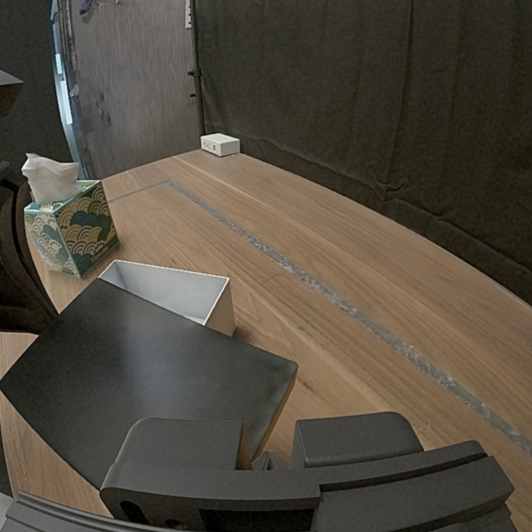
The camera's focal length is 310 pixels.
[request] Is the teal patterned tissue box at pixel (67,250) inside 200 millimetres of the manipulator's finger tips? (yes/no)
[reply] no
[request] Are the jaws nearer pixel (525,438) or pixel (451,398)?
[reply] pixel (451,398)
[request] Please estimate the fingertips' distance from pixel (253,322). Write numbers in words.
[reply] two hundred forty-five millimetres
